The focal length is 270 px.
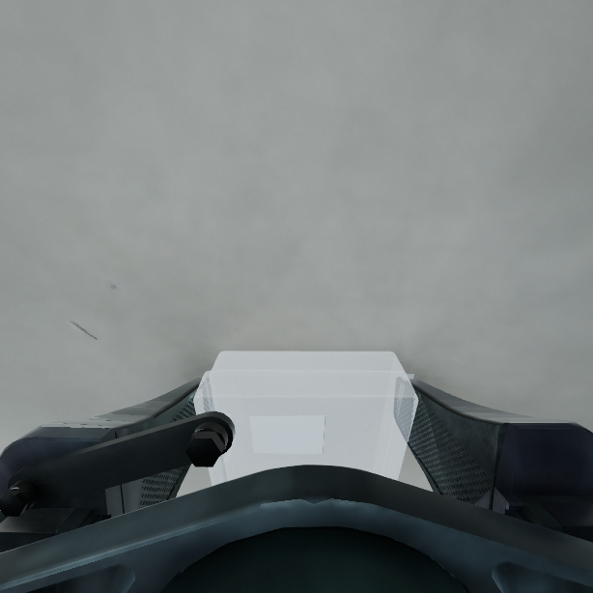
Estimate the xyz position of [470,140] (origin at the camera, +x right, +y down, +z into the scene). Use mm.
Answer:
(60, -54, 92)

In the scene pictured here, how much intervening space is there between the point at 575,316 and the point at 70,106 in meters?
0.218

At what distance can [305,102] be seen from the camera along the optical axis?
88mm

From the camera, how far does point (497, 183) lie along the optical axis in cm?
9.8

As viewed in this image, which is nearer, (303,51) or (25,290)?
(303,51)

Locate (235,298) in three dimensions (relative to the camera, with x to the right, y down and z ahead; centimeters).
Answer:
(-2.7, 0.1, 12.3)

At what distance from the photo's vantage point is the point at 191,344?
0.446 ft

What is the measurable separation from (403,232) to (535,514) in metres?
0.089

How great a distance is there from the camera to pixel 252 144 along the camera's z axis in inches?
3.71

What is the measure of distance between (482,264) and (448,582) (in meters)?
0.108

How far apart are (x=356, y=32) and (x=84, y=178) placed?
103 millimetres

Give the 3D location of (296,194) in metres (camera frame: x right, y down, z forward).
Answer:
(0.000, -0.038, 0.102)

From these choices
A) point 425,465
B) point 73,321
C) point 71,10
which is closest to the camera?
point 71,10

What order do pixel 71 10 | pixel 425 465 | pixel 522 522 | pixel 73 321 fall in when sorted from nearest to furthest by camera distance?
pixel 522 522, pixel 71 10, pixel 425 465, pixel 73 321

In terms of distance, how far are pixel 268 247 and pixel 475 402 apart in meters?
0.144

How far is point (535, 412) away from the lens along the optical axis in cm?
15.5

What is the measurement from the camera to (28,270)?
11.9 centimetres

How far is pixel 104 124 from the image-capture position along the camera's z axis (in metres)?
0.092

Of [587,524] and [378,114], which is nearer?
[587,524]

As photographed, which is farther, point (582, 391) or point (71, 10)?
point (582, 391)

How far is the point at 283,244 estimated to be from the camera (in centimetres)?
11.1

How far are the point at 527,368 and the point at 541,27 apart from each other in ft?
0.461

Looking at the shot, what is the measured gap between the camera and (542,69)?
83mm
